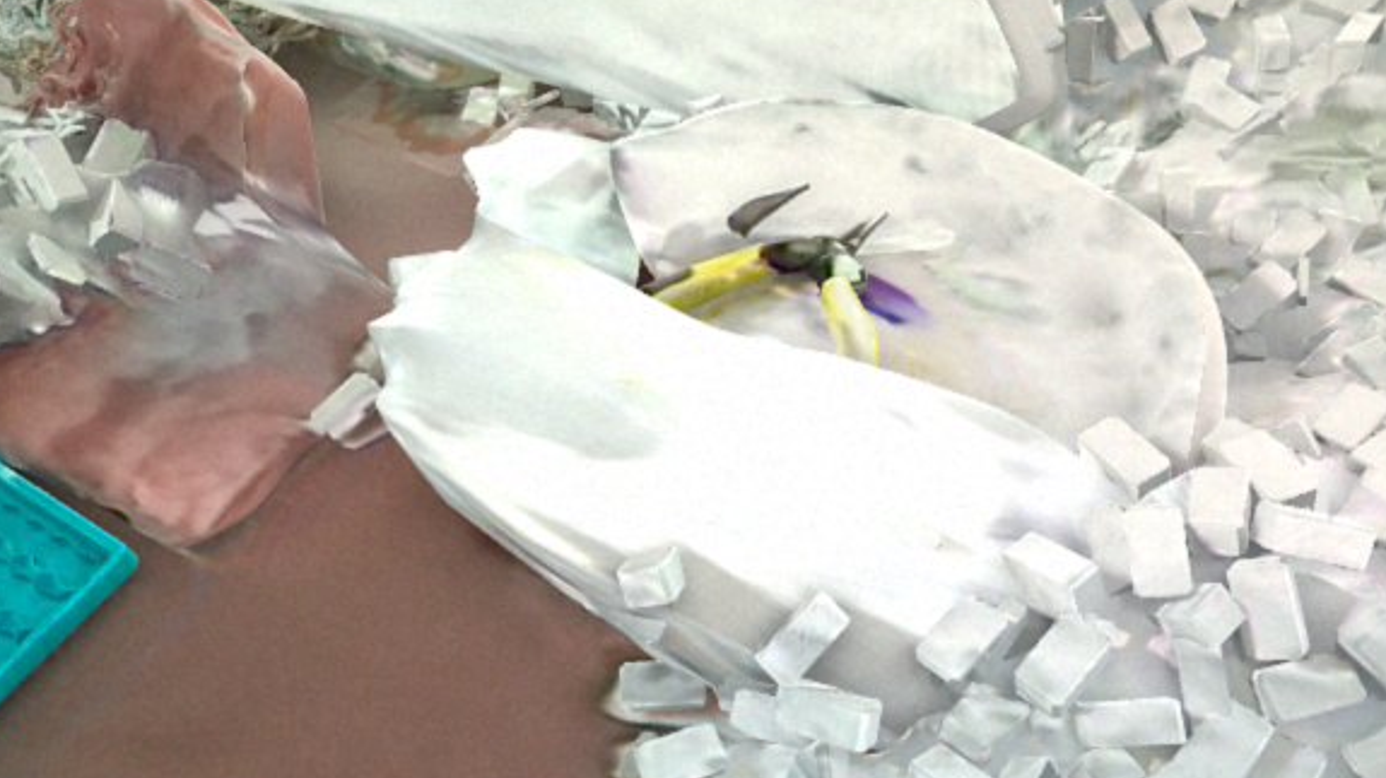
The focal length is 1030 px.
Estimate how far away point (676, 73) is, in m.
0.463
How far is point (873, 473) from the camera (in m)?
0.316
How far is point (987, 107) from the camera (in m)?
0.455
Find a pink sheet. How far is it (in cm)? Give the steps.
Pixel: (227, 403)
Edge pixels: (74, 493), (289, 76)
Apparent span = sqrt((289 - 74)**2 + (493 - 76)**2) = 469 px
True span ~ 17.1 cm
Depth = focal length * true span / apparent span = 1030 * 17.1 / 469 = 37.6 cm
